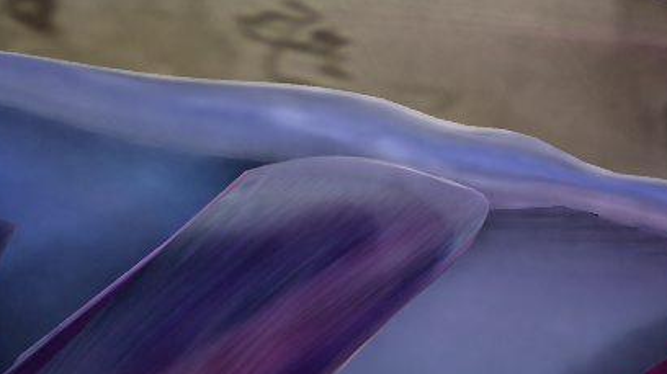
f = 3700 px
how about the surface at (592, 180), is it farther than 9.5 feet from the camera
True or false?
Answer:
False
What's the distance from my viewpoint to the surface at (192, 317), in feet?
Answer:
4.2 feet
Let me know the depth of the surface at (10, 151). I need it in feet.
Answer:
4.2 feet
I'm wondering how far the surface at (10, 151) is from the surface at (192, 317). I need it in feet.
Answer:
0.3 feet
